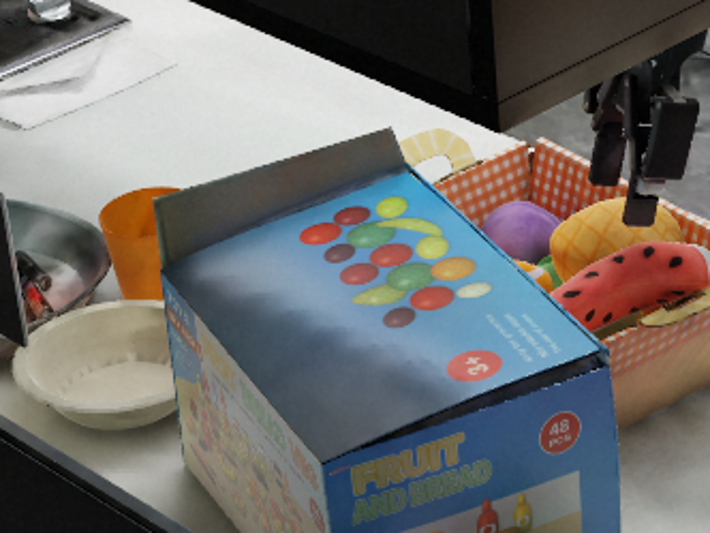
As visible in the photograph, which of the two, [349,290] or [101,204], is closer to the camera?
[349,290]

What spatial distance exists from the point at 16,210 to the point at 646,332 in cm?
60.1

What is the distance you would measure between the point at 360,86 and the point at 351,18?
3.682 ft

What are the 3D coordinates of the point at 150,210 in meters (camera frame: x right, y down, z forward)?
(-0.160, -0.044, 2.256)

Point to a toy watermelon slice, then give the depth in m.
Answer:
[589, 290], 1.992 m

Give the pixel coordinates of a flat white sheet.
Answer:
(31, 90)

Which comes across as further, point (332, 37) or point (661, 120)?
point (661, 120)

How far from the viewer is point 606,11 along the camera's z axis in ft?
4.587

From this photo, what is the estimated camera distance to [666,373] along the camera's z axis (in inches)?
80.01

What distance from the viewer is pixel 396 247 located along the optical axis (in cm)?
193.7

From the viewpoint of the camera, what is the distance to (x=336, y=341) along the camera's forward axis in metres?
1.849

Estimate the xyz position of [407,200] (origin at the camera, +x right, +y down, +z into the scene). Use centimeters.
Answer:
(3.6, -4.6, 199.0)

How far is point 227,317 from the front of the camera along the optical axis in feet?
6.236

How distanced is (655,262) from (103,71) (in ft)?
2.550

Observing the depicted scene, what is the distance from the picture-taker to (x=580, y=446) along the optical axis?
182.5 centimetres

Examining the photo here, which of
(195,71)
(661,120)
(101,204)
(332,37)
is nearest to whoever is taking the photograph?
(332,37)

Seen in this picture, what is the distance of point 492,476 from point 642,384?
0.252m

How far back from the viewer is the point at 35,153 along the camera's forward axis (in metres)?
2.494

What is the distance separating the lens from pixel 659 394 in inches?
80.48

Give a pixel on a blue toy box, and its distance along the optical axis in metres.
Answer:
(428,486), 1.784 metres
